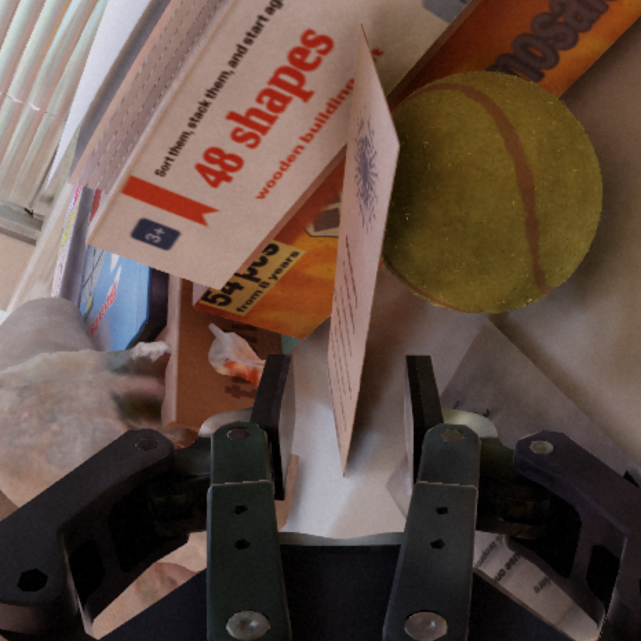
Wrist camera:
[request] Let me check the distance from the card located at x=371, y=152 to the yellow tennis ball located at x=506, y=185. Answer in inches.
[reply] 1.2 in or so.
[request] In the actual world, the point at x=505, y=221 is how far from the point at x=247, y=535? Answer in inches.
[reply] 3.3 in
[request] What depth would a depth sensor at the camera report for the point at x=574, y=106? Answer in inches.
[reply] Estimated at 7.6 in.
